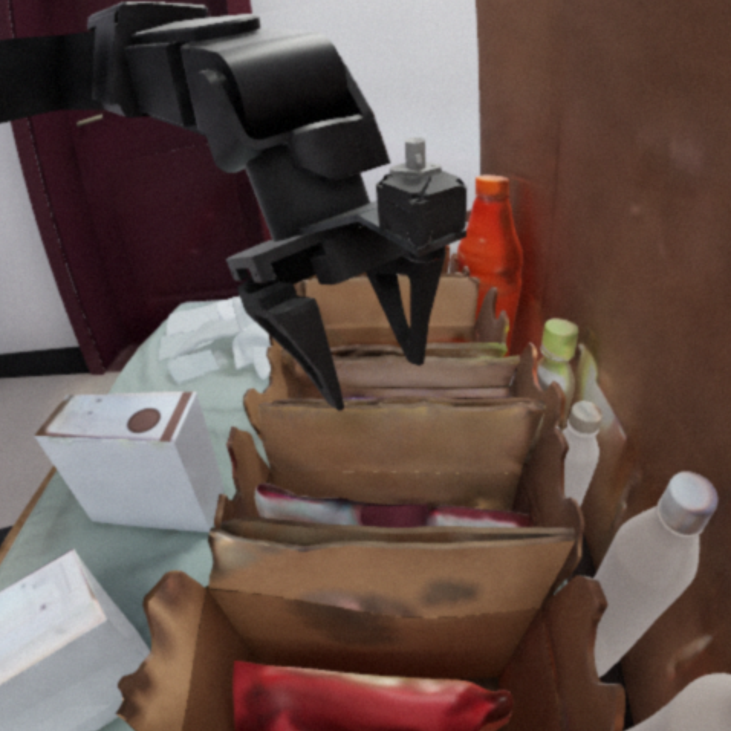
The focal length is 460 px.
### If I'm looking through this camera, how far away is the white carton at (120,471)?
The camera is 421 mm from the white carton at (120,471).

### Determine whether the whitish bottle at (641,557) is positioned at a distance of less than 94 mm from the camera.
No.

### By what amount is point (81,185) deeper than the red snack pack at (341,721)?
About 1309 mm further away.

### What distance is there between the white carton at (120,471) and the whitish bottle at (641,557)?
I'd say 460 mm.

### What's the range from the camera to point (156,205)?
Point (156,205) sits about 1593 mm away.

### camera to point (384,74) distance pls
Somewhere near 1160 mm.

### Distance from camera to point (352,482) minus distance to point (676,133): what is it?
Point (352,482) is 121 mm farther back.

